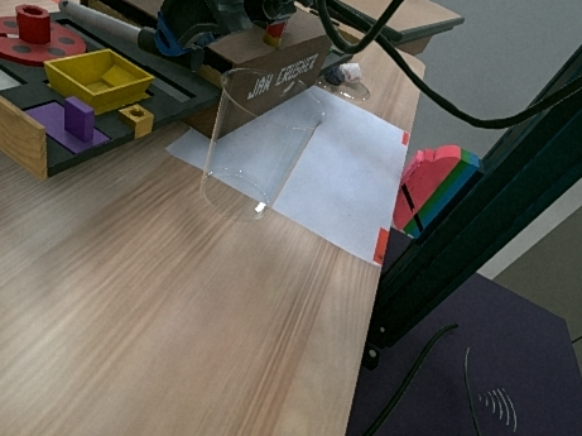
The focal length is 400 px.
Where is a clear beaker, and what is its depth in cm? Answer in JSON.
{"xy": [264, 138], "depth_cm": 25.4}
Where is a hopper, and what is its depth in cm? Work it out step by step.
Location: (99, 68)
Opposite edges: (56, 91), (148, 73)
Span in the image = sqrt((148 - 56)^2 + (91 - 73)^2) = 94 px
Actual span ≈ 6.8 cm
Depth = focal length * actual span / span in the image = 400 * 6.8 / 94 = 28.9 cm
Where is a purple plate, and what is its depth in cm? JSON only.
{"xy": [66, 132], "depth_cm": 24.7}
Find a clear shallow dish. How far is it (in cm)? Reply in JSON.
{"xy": [349, 92], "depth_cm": 56.9}
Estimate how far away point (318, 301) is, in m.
0.279
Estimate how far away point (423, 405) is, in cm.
51.2
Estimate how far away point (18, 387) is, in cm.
18.6
